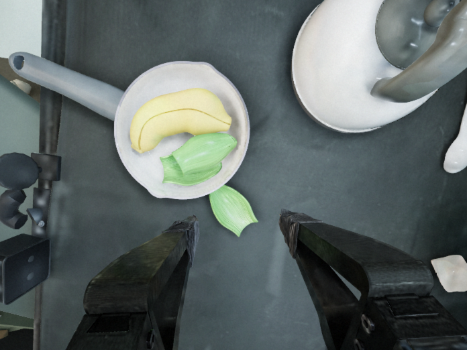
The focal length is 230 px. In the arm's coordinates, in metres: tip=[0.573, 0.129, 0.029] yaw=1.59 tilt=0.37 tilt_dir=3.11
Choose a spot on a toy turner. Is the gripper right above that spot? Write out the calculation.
Toy turner: at (457, 269)
Spot straight below the gripper: (229, 195)
Offset right in the picture ≈ 0.243 m
Offset up in the picture ≈ -0.095 m
Picture right, in the arm's axes = (cos(yaw), sin(yaw)) = (cos(1.59), sin(1.59)) = (-0.019, 1.000)
Picture up, in the arm's axes = (-sin(yaw), cos(yaw)) = (-1.000, -0.019)
Move = offset right * picture right + offset up * picture up = 0.243 * (-0.019, 1.000) + (-0.095) * (-1.000, -0.019) = (0.090, 0.245) m
New position = tip + move = (0.573, 0.129) + (0.090, 0.245) = (0.663, 0.374) m
Distance to move = sqrt(0.090^2 + 0.245^2) = 0.261 m
Lined up (within 0.02 m)? 0.261 >= 0.02, so no
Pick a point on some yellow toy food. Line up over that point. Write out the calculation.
Yellow toy food: at (192, 115)
Spot straight below the gripper: (229, 195)
Offset right in the picture ≈ -0.029 m
Offset up in the picture ≈ 0.073 m
Picture right, in the arm's axes = (cos(yaw), sin(yaw)) = (cos(1.59), sin(1.59)) = (-0.019, 1.000)
Picture up, in the arm's axes = (-sin(yaw), cos(yaw)) = (-1.000, -0.019)
Move = offset right * picture right + offset up * picture up = -0.029 * (-0.019, 1.000) + 0.073 * (-1.000, -0.019) = (-0.072, -0.030) m
New position = tip + move = (0.573, 0.129) + (-0.072, -0.030) = (0.501, 0.099) m
Distance to move = sqrt((-0.072)^2 + (-0.030)^2) = 0.078 m
Lined up before moving (within 0.02 m)? 0.078 >= 0.02, so no
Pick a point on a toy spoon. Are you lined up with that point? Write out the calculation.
Toy spoon: at (455, 153)
Spot straight below the gripper: (229, 195)
Offset right in the picture ≈ 0.224 m
Offset up in the picture ≈ 0.031 m
Picture right, in the arm's axes = (cos(yaw), sin(yaw)) = (cos(1.59), sin(1.59)) = (-0.019, 1.000)
Picture up, in the arm's axes = (-sin(yaw), cos(yaw)) = (-1.000, -0.019)
Move = offset right * picture right + offset up * picture up = 0.224 * (-0.019, 1.000) + 0.031 * (-1.000, -0.019) = (-0.035, 0.223) m
New position = tip + move = (0.573, 0.129) + (-0.035, 0.223) = (0.538, 0.352) m
Distance to move = sqrt((-0.035)^2 + 0.223^2) = 0.226 m
Lined up (within 0.02 m)? 0.226 >= 0.02, so no
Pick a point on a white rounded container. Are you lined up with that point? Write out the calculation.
White rounded container: at (349, 60)
Spot straight below the gripper: (229, 195)
Offset right in the picture ≈ 0.085 m
Offset up in the picture ≈ 0.101 m
Picture right, in the arm's axes = (cos(yaw), sin(yaw)) = (cos(1.59), sin(1.59)) = (-0.019, 1.000)
Picture up, in the arm's axes = (-sin(yaw), cos(yaw)) = (-1.000, -0.019)
Move = offset right * picture right + offset up * picture up = 0.085 * (-0.019, 1.000) + 0.101 * (-1.000, -0.019) = (-0.103, 0.083) m
New position = tip + move = (0.573, 0.129) + (-0.103, 0.083) = (0.470, 0.212) m
Distance to move = sqrt((-0.103)^2 + 0.083^2) = 0.132 m
Lined up (within 0.02 m)? 0.132 >= 0.02, so no
